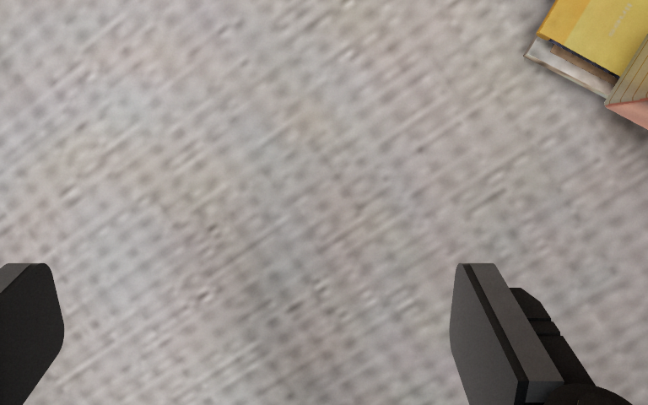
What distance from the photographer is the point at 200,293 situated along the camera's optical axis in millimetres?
231

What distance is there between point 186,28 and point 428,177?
11.7 cm

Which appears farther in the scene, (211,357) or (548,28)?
(211,357)

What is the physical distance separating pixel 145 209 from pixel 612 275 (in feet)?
0.64

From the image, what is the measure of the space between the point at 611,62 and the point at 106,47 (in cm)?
19.8

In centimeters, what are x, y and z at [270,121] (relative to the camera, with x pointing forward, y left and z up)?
(21.9, 2.2, 3.4)

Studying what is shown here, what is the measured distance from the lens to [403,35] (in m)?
0.21

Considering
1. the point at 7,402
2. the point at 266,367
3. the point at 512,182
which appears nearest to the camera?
the point at 7,402

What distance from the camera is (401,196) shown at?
21.7cm

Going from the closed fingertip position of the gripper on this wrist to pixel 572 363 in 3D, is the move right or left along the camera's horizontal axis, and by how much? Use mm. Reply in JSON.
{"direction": "right", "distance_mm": 55}

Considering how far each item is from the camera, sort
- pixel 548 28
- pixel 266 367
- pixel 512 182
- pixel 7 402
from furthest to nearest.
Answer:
pixel 266 367
pixel 512 182
pixel 548 28
pixel 7 402

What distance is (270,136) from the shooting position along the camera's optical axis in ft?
0.72

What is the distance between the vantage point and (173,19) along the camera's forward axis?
0.22 metres

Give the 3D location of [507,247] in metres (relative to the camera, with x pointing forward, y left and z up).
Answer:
(0.214, -0.074, -0.018)

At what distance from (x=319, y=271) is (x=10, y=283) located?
0.14m

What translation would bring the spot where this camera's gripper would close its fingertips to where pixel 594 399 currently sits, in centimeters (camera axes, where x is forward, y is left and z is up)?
(-5.0, -5.0, -0.7)

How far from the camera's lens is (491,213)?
0.21 meters

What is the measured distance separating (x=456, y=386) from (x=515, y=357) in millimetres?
155

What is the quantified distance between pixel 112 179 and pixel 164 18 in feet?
0.24

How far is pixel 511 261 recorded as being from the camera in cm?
21.5

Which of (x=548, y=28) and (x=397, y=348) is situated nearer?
(x=548, y=28)

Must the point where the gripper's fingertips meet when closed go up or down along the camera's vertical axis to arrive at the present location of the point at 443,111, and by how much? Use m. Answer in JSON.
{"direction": "up", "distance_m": 0.055}

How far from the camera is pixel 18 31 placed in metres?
0.23

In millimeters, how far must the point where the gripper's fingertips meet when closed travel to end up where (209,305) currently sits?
120

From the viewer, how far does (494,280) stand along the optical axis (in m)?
0.10

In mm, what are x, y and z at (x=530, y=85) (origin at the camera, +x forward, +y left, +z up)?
(206, -80, 46)

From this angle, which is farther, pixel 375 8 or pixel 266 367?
pixel 266 367
